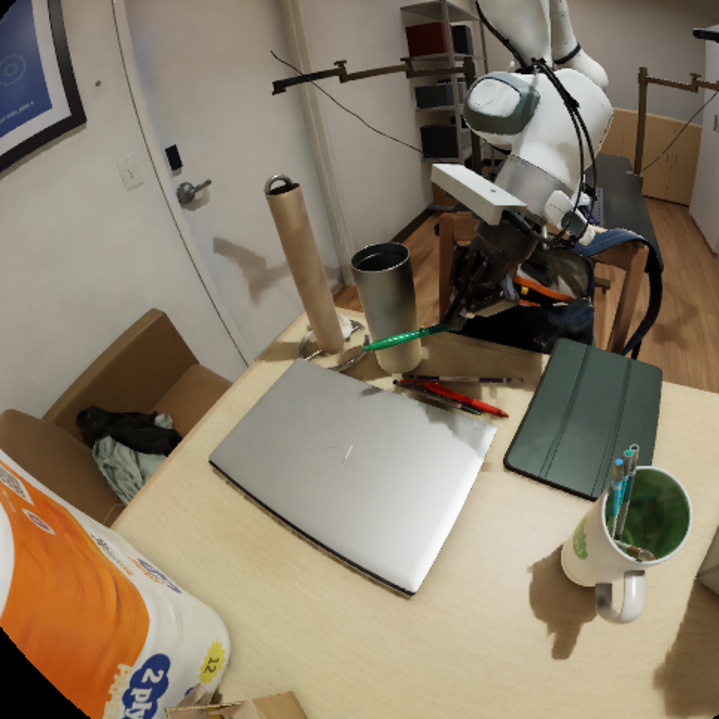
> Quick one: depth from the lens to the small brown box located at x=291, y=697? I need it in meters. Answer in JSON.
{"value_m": 0.237}
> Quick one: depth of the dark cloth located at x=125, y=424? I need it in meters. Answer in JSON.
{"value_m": 0.861}
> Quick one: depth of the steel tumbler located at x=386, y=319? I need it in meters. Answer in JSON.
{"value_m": 0.462}
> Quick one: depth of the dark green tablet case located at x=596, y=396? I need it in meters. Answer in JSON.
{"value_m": 0.402}
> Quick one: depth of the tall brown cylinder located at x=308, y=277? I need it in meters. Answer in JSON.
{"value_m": 0.493}
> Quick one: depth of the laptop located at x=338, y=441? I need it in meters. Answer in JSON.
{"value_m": 0.454}
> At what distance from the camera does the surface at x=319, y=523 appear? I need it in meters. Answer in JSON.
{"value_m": 0.377}
